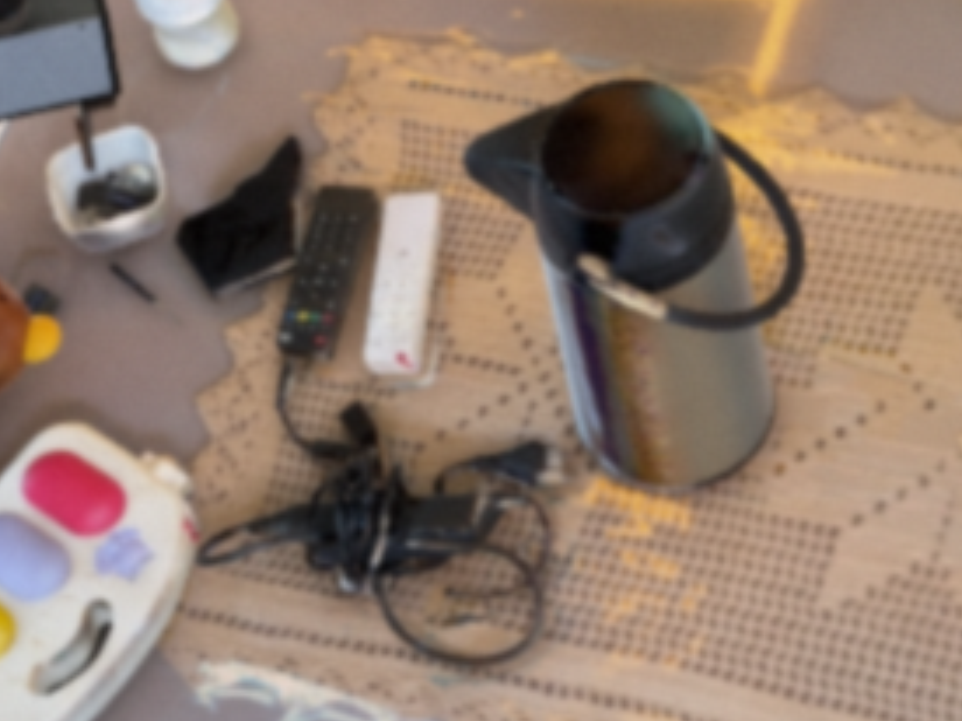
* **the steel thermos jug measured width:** 0.16 m
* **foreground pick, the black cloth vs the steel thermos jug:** The steel thermos jug
